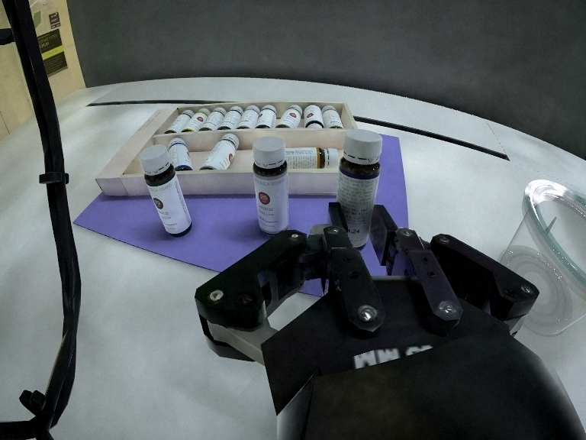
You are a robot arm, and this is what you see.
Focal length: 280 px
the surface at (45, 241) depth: 0.216 metres
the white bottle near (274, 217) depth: 0.206 metres
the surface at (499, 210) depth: 0.247 metres
